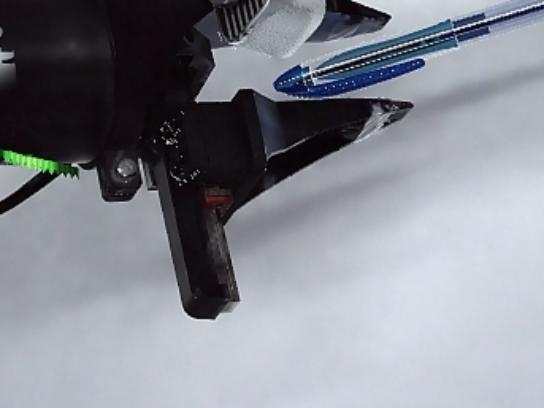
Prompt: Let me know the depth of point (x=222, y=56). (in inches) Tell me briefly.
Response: About 29.6 inches.

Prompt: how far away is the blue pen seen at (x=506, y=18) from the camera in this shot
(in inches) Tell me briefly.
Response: The blue pen seen at (x=506, y=18) sits about 26.1 inches away.

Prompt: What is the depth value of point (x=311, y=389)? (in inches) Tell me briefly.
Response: Point (x=311, y=389) sits about 27.5 inches away.

